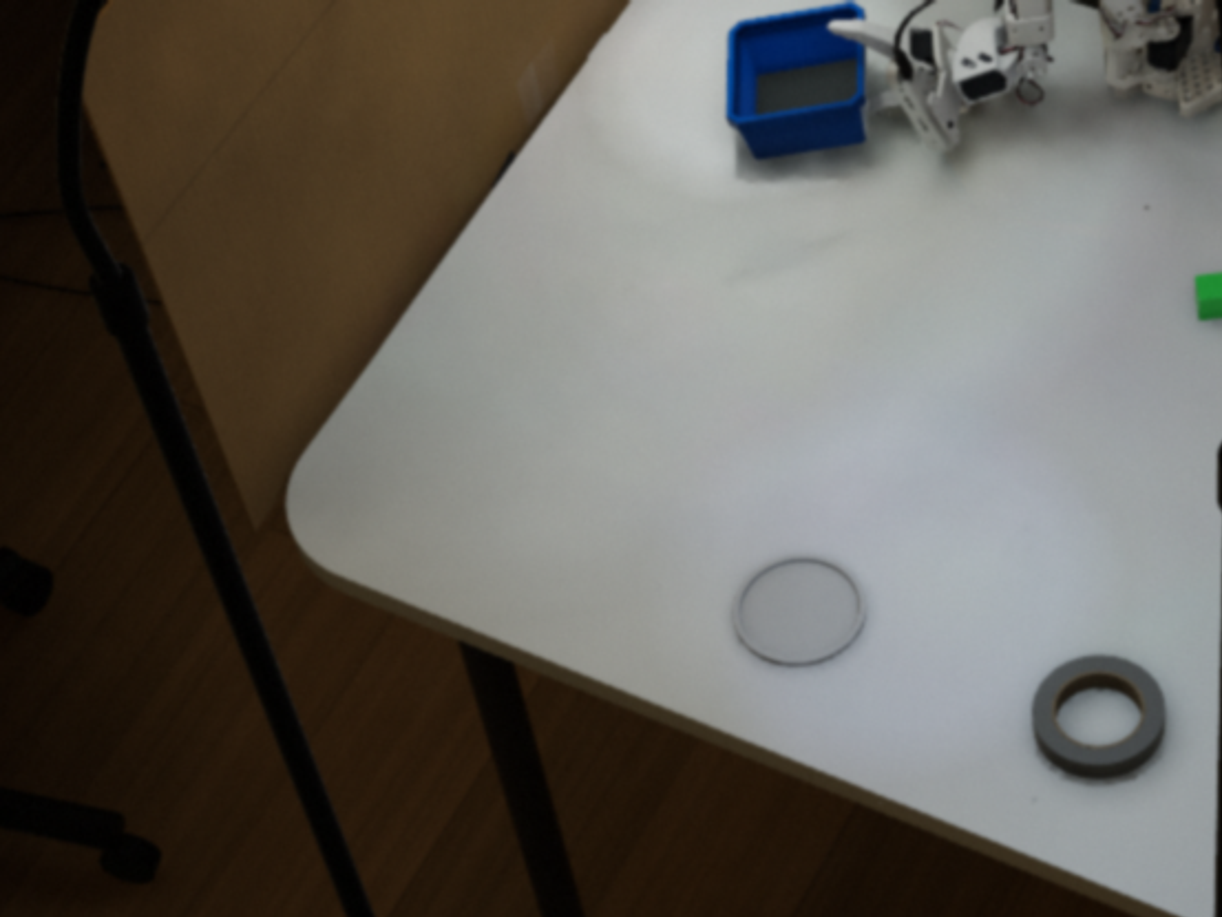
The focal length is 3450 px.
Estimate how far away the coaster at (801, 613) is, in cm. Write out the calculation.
Physical size ≈ 10.0 cm
Opposite edges: (731, 610), (866, 610)
Apparent size = 866 - 731 = 135 px
Depth = focal length * physical size / apparent size = 3450 * 10.0 / 135 = 255.6 cm
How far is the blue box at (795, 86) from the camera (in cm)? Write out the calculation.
Physical size ≈ 11.8 cm
Opposite edges: (795, 11), (795, 154)
Apparent size = 154 - 11 = 143 px
Depth = focal length * physical size / apparent size = 3450 * 11.8 / 143 = 284.7 cm
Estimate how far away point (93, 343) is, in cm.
375.4
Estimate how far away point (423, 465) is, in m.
2.67
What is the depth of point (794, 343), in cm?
269.5
